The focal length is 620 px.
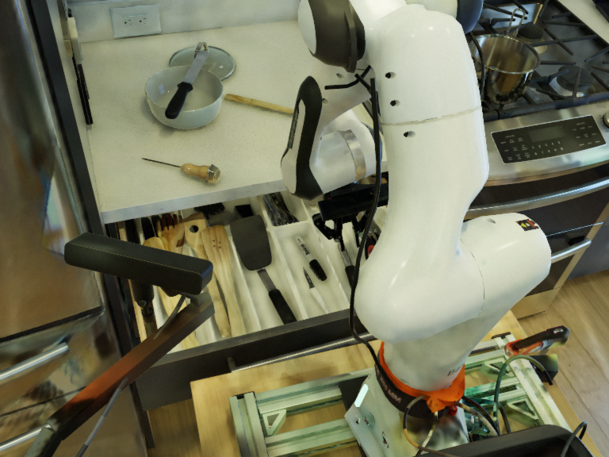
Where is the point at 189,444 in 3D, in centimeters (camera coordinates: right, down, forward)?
(-34.7, 65.0, 186.7)

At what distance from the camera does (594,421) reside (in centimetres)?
201.6

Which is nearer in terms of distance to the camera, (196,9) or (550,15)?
(196,9)

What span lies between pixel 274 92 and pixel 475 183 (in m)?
0.98

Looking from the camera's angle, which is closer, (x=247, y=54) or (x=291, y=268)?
(x=291, y=268)

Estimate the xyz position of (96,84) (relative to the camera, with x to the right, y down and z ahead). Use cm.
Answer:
(-51.2, -35.4, 152.8)

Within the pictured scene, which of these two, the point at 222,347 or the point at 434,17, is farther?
the point at 222,347

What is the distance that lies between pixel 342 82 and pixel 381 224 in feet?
2.14

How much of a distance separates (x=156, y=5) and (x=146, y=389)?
101.6 centimetres

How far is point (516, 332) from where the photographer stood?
1.15 metres

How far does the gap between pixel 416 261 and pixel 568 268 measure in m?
1.60

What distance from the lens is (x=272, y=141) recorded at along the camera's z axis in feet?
4.71

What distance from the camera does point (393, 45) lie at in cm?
63.9

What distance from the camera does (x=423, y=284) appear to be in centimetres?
66.4

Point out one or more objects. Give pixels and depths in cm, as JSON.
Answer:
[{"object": "steel pot", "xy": [509, 66], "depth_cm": 158.6}, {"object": "wooden spatula", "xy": [214, 244], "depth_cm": 134.8}, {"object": "black turner", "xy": [253, 256], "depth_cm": 137.4}]

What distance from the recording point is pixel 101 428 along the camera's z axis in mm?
1450

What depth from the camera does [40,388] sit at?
123.5 centimetres

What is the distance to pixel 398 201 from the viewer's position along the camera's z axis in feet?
2.25
